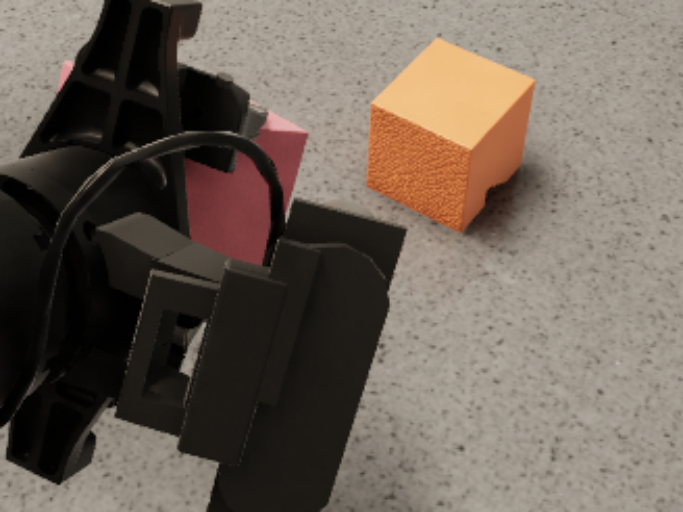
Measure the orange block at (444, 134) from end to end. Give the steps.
Physical size ≈ 8.5 cm
Edges: (408, 208), (483, 58)
Apparent size = √((483 − 408)² + (208 − 58)²) = 168 px
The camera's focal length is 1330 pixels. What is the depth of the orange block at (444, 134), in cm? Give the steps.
Distance from the camera = focal length × physical size ÷ apparent size = 1330 × 8.5 ÷ 168 = 67.3 cm
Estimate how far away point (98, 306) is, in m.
0.325
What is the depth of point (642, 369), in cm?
62.3
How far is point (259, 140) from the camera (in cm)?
42.6
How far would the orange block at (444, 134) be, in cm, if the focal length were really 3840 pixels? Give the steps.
Distance from the camera = focal length × physical size ÷ apparent size = 3840 × 8.5 ÷ 168 = 194.3 cm
